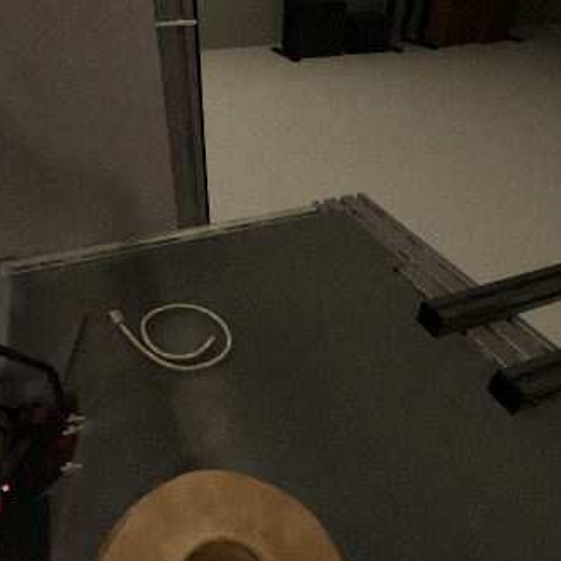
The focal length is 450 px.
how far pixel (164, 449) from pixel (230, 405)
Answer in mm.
approx 67 millimetres
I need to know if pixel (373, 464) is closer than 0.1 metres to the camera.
No
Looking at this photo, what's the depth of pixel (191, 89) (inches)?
Somewhere near 21.1 inches.
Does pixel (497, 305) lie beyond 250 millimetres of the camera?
Yes
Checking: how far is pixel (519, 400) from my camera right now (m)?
Roughly 0.382 metres.
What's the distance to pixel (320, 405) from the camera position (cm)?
38.9 centimetres from the camera.
